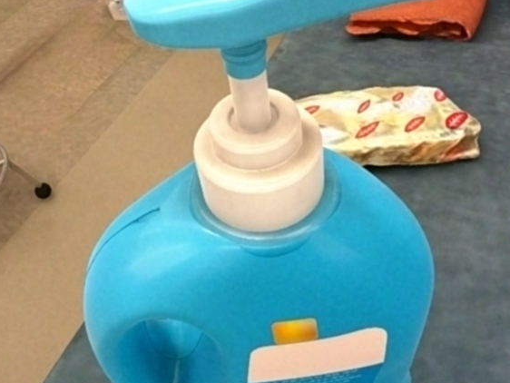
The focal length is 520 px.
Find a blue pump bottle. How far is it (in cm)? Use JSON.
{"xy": [290, 316], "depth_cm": 15.4}
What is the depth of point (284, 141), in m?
0.13
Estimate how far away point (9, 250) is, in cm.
139.3
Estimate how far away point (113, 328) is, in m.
0.17
